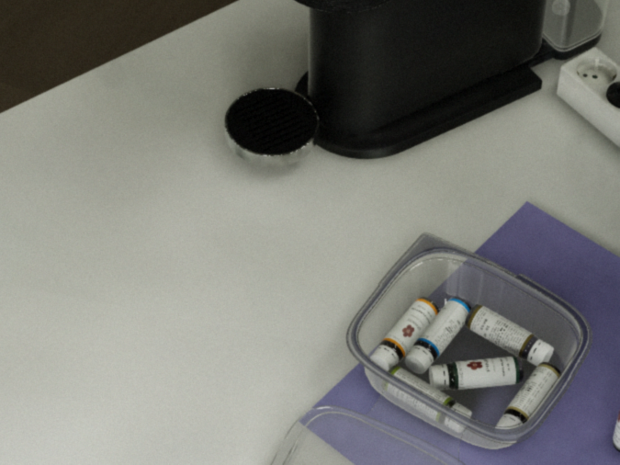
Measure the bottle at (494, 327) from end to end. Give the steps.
Physical size ≈ 6.3 cm
Opposite edges: (468, 312), (530, 348)
Size in pixels = √((530 − 468)² + (348 − 312)²) = 72 px
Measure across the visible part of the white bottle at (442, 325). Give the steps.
Physical size ≈ 2.4 cm
Opposite edges: (433, 318), (455, 335)
Size in pixels = √((455 − 433)² + (335 − 318)²) = 28 px
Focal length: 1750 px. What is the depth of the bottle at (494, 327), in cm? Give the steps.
Depth = focal length × physical size ÷ size in pixels = 1750 × 6.3 ÷ 72 = 153.1 cm
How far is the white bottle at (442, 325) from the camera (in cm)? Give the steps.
Depth = focal length × physical size ÷ size in pixels = 1750 × 2.4 ÷ 28 = 150.0 cm
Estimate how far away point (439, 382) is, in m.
1.49
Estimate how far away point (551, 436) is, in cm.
147.4
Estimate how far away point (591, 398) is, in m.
1.50
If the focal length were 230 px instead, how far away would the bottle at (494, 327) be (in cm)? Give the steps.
Depth = focal length × physical size ÷ size in pixels = 230 × 6.3 ÷ 72 = 20.1 cm
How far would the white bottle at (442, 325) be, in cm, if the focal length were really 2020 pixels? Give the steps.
Depth = focal length × physical size ÷ size in pixels = 2020 × 2.4 ÷ 28 = 173.1 cm
